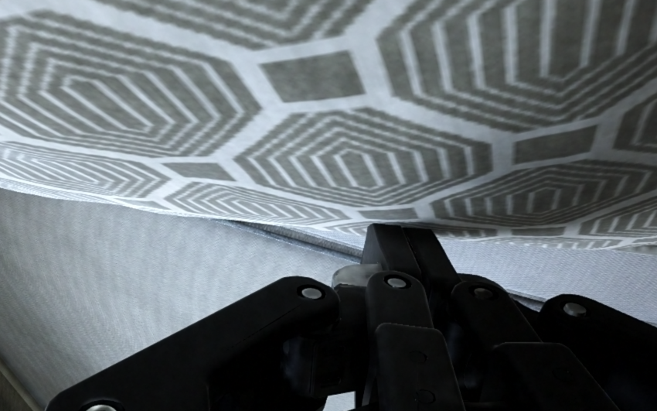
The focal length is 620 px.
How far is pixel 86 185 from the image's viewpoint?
14.8 centimetres

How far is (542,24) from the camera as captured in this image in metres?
0.078

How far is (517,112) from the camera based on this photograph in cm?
9.6

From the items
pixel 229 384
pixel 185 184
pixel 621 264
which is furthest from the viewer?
pixel 621 264

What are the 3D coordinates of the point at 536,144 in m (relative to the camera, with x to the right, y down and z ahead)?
(0.035, -0.010, 0.107)

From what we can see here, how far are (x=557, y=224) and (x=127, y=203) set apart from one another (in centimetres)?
11.3

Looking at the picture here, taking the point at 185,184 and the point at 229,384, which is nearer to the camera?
the point at 229,384

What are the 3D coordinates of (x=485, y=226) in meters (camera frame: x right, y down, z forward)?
(0.039, 0.005, 0.160)

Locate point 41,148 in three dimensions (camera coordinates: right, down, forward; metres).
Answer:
(-0.055, -0.011, 0.115)

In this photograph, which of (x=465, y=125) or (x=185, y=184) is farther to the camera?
(x=185, y=184)

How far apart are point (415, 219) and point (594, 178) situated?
0.041 metres

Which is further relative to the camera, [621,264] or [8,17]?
[621,264]

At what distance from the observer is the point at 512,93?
91 mm

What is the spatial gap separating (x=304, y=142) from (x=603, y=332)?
0.064 m

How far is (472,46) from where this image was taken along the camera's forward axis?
0.081m

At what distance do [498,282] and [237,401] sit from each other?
24.7 cm

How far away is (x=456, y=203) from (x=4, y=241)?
42.8cm

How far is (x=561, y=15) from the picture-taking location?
76 millimetres

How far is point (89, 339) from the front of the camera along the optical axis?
538mm

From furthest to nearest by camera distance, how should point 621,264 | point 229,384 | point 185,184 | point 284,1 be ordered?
1. point 621,264
2. point 185,184
3. point 229,384
4. point 284,1

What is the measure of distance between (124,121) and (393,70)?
46mm

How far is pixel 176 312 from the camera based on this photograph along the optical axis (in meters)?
0.432

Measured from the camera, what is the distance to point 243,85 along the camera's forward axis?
0.091m
